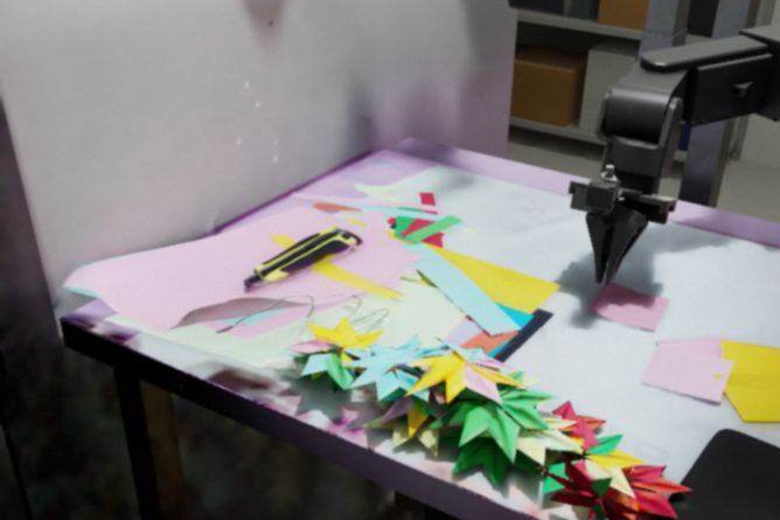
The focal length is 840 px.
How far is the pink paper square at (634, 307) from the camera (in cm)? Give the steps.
Physical span ≈ 7.1 cm
Edge pixels: (596, 296), (661, 316)
Apparent span = √((661 - 596)² + (316 - 296)²) = 68 px
Depth = focal length × physical span / apparent span = 840 × 7.1 / 68 = 87.7 cm
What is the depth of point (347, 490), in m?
1.51
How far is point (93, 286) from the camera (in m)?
0.84
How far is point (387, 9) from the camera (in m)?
1.20
